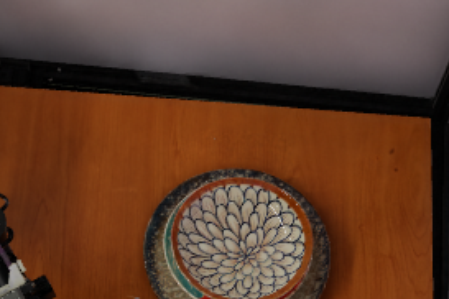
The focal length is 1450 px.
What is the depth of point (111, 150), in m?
2.238
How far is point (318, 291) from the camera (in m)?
2.102
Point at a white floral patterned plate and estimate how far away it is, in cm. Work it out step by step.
Pixel: (212, 225)
Edge pixels: (171, 241), (314, 241)
Span in pixels = 314 − 171 = 143 px
Actual span ≈ 20.5 cm
Depth = focal length × actual span ÷ span in pixels = 1450 × 20.5 ÷ 143 = 207.9 cm
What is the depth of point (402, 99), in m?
2.287
